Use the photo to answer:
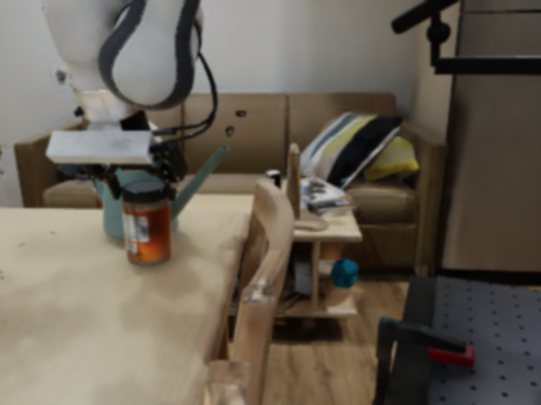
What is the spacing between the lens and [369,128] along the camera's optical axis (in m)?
2.52

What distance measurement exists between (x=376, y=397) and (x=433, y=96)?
7.108ft

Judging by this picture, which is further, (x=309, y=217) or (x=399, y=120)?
(x=399, y=120)

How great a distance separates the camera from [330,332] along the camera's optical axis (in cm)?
197.9

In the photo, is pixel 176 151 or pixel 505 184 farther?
pixel 505 184

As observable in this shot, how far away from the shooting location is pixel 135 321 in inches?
25.53

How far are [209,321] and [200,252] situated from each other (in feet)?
0.75

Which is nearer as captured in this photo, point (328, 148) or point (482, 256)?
point (482, 256)

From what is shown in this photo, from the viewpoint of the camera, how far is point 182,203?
871 millimetres

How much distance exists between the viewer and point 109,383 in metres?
0.53

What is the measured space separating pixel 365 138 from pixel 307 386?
1.27m

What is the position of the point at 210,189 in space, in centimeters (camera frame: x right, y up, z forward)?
(-28.8, 6.4, 241.6)

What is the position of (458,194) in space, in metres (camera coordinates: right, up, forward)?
(0.818, 0.034, 2.253)

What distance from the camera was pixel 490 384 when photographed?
464 millimetres

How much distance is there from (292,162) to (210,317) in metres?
1.29

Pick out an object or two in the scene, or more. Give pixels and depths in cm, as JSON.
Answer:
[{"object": "dining chair", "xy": [278, 245], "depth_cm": 60.8}, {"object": "jar", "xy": [155, 225], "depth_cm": 78.8}, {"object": "light blue watering can", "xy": [193, 187], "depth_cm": 84.7}]

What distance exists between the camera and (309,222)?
1910mm

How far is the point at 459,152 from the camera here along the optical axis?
2197 millimetres
